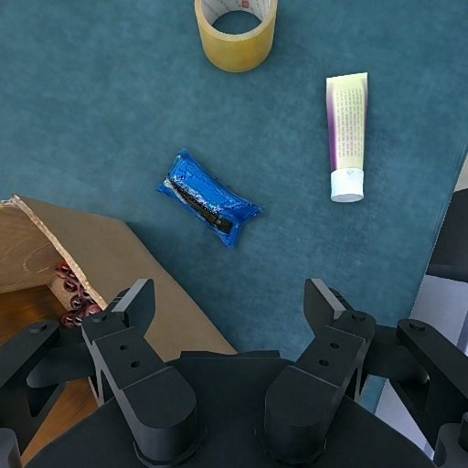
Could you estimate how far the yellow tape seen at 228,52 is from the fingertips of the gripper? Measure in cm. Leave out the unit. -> 28.8
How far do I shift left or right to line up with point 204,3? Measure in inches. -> 1.1 left
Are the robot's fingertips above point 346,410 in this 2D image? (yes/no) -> yes
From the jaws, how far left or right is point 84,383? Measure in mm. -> 149 left
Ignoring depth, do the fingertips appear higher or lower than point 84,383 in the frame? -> higher
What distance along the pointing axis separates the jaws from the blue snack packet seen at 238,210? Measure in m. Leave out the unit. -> 0.170
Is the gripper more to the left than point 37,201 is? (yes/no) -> no
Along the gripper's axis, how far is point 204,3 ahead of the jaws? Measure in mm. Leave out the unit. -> 221
